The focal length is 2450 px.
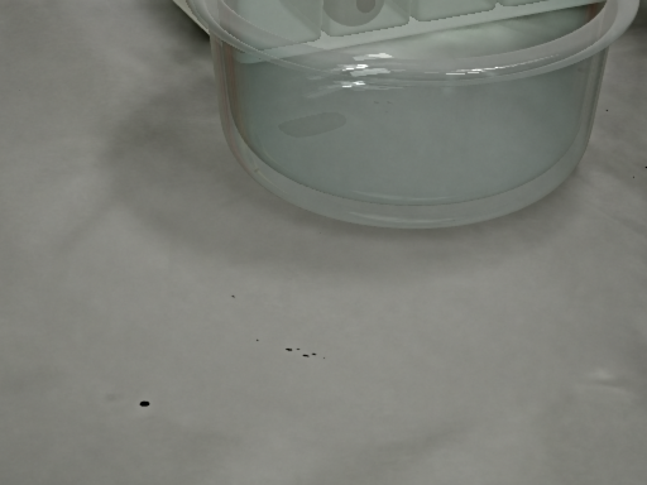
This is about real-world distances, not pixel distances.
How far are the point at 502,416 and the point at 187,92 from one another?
16.2 cm

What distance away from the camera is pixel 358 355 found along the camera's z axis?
50.6cm

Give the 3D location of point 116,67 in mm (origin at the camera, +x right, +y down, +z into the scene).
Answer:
(-52, -44, 619)

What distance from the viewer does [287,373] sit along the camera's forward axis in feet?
1.639

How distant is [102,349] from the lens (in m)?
0.505

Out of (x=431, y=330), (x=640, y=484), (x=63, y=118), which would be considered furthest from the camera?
(x=63, y=118)

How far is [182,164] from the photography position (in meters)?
0.579

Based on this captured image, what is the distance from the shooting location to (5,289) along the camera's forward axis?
52.3cm

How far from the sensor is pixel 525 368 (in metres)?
0.504

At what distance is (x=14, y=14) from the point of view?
65.1cm

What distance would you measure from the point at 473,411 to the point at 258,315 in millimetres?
57

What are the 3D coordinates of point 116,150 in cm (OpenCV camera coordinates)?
(-4.9, -2.2, 58.3)

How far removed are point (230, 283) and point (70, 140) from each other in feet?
0.248

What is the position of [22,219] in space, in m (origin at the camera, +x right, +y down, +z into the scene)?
(-0.068, -0.005, 0.550)

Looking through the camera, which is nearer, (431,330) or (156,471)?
(156,471)

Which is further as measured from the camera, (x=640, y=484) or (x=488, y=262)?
(x=488, y=262)

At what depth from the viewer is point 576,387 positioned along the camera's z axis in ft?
1.630

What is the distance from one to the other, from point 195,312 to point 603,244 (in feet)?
0.317

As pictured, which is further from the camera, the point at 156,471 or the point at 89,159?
the point at 89,159

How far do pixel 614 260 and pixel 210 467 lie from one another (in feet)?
0.403

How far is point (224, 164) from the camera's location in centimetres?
58.1

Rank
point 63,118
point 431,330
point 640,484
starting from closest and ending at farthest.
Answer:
point 640,484
point 431,330
point 63,118
